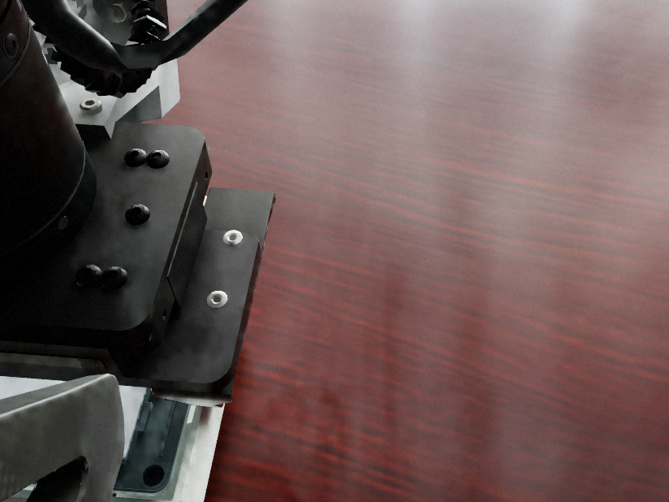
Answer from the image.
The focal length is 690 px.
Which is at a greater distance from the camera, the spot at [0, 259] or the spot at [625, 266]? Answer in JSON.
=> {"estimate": "spot at [625, 266]"}
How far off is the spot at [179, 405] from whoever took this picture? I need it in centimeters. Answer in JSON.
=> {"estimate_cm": 23.7}
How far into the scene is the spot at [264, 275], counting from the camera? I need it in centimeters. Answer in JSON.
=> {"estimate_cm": 32.1}
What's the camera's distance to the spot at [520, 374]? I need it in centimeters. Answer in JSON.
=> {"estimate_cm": 28.7}
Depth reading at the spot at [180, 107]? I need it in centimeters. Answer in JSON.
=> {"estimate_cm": 38.8}
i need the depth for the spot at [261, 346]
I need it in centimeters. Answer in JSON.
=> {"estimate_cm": 30.0}
